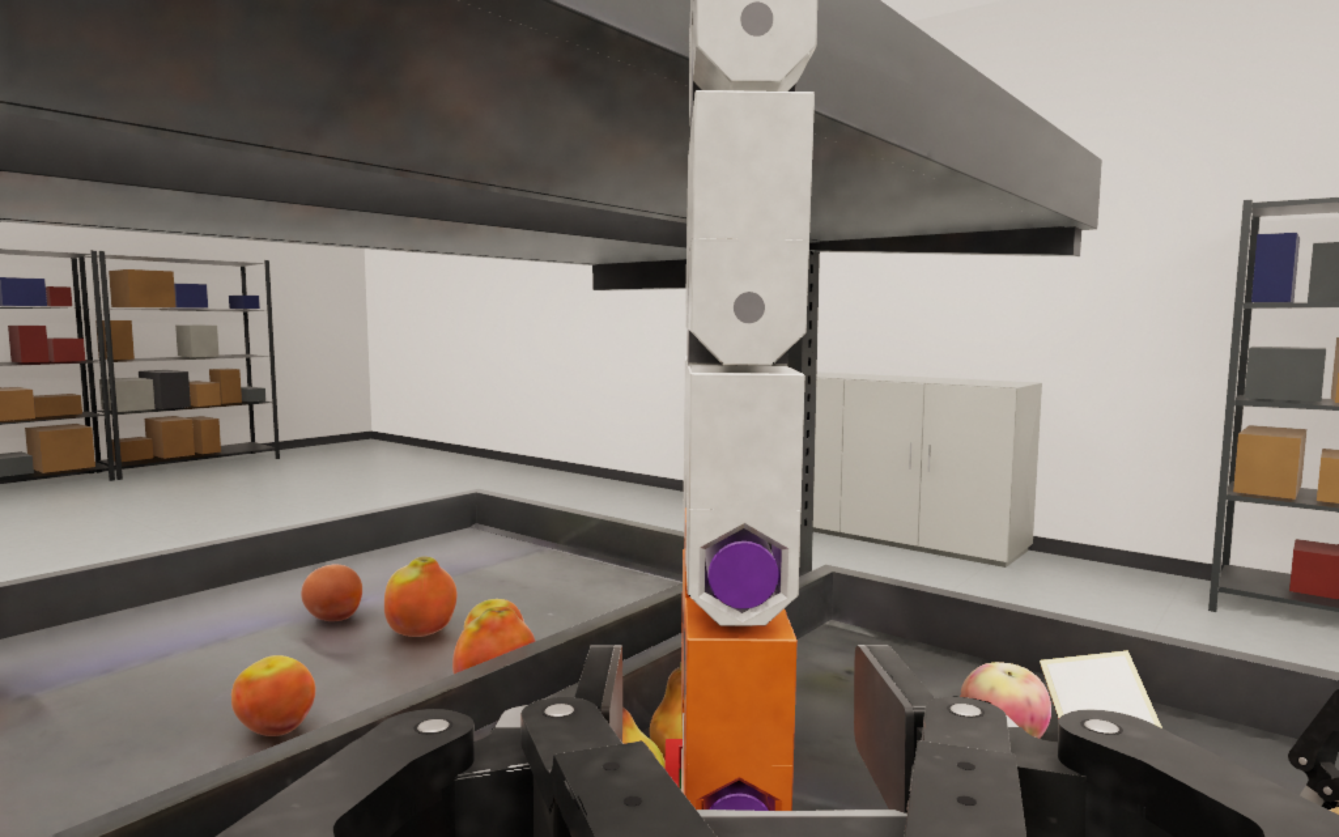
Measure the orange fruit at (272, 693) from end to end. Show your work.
Real size ≈ 7.8 cm
Edges: (247, 668), (301, 723)
Size in pixels = √((301 − 247)² + (723 − 668)²) = 77 px
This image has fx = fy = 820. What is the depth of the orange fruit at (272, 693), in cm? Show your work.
Distance from the camera = focal length × real size / size in pixels = 820 × 7.8 / 77 = 83.1 cm
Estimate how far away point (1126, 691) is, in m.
0.83
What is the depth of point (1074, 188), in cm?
82.0
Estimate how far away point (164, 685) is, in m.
0.95
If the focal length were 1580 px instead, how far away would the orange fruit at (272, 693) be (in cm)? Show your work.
Distance from the camera = focal length × real size / size in pixels = 1580 × 7.8 / 77 = 160.1 cm
